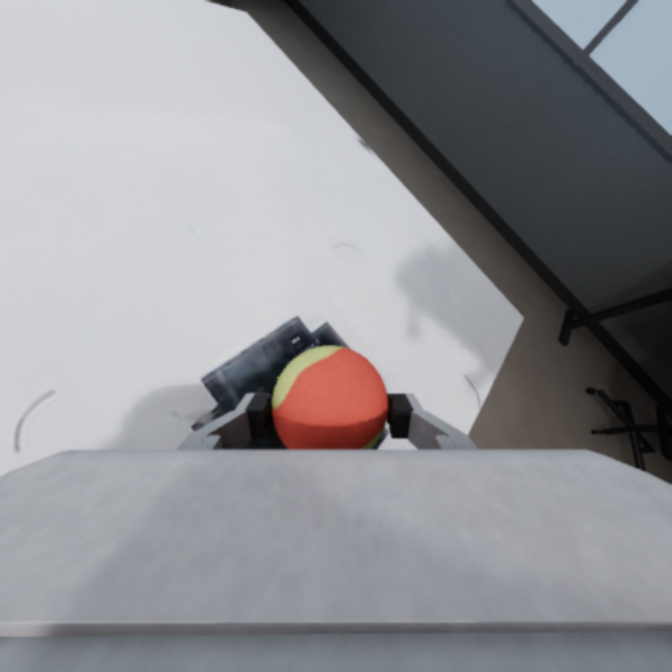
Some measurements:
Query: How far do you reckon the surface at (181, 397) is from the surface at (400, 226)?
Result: 37.3 centimeters
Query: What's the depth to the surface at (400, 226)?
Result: 35.1 centimeters
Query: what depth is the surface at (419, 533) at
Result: 5.0 centimeters
